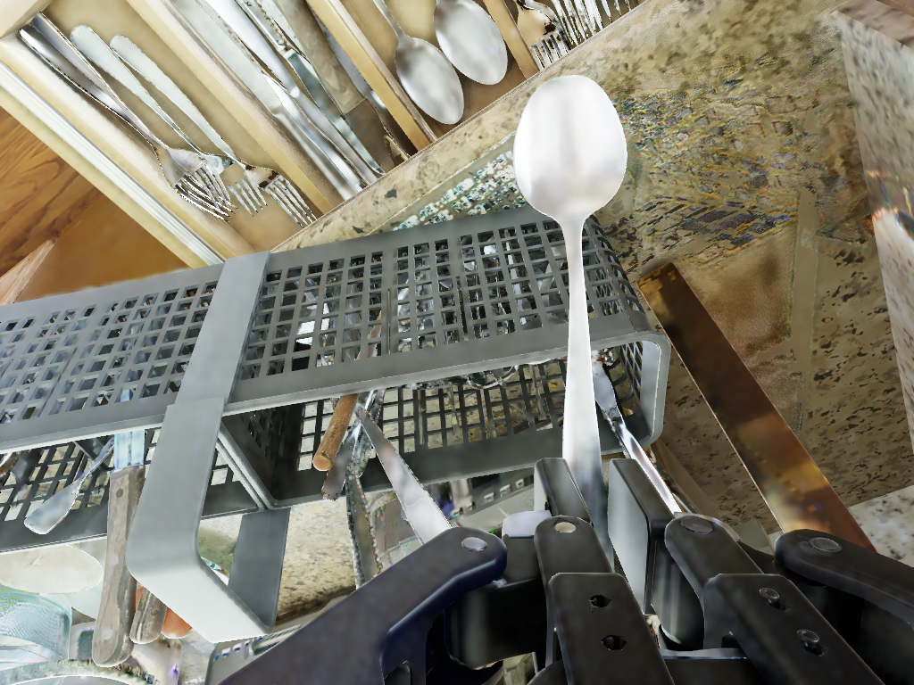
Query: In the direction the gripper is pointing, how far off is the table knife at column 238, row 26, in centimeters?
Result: 29.7 centimeters.
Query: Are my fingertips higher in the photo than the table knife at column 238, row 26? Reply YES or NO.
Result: NO.
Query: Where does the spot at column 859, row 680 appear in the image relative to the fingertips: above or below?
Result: Below.
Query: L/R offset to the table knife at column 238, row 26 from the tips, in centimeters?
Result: Left: 18.7 centimeters.
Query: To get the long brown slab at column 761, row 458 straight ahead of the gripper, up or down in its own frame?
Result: Down.
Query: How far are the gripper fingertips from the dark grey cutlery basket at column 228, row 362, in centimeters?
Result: 23.7 centimeters.
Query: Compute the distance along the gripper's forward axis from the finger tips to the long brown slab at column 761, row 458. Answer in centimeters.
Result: 15.4 centimeters.
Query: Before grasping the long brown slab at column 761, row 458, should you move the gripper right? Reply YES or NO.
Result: YES.
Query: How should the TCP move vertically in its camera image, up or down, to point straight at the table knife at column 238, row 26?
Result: Up.
